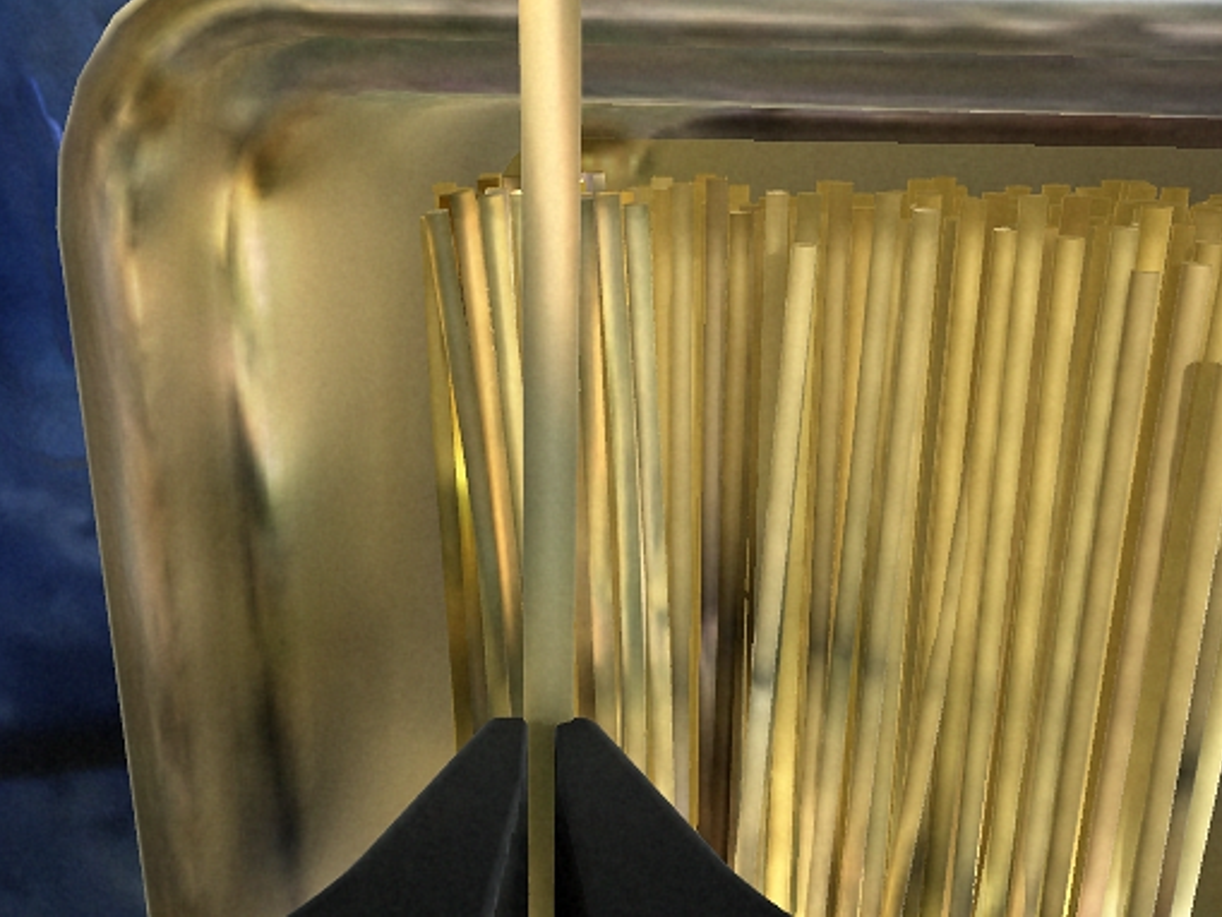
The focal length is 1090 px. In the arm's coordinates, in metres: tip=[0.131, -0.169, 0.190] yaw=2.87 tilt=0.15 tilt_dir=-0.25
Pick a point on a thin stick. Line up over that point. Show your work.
Thin stick: at (1182, 344)
Going straight down, the gripper lands at: (628, 409)
Error right in the image ≈ 0.078 m
Error up in the image ≈ 0.015 m
Image right, in the arm's axes = (cos(yaw), sin(yaw)) = (cos(2.87), sin(2.87)) = (-0.963, 0.268)
Image up, in the arm's axes = (-sin(yaw), cos(yaw)) = (-0.268, -0.963)
Move = error right * image right + error up * image up = 0.078 * (-0.963, 0.268) + 0.015 * (-0.268, -0.963) = (-0.079, 0.006) m
Target = tip + move = (0.131, -0.169) + (-0.079, 0.006) = (0.052, -0.163) m
Distance to move = sqrt((-0.079)^2 + 0.006^2) = 0.079 m
Lined up before moving (within 0.02 m)? 0.079 >= 0.02, so no
